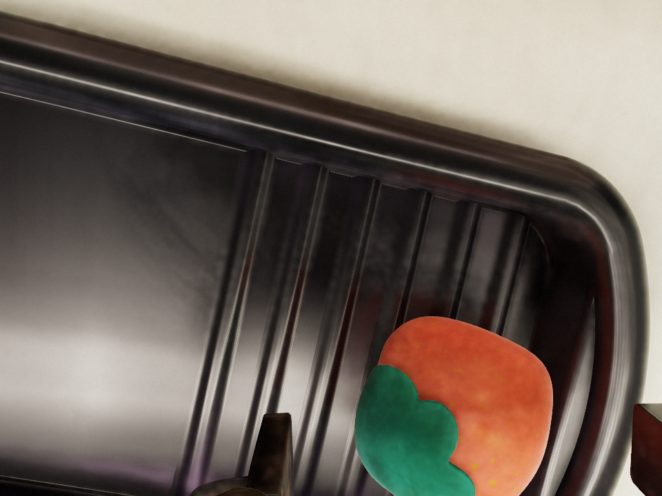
the depth at the point at (648, 76)? Round it. Answer in a sentence. That's 8 inches.
what depth is the point at (334, 2) at
Round it. Tell me briefly. Looks like 7 inches.
The light red plush fruit at (407, 430) — depth? Round it. Answer in a sentence. The depth is 6 inches.
Give me the direct distance from the point at (648, 76) to the light red plush fruit at (407, 430). Round it. Tell me briefly. approx 6 inches
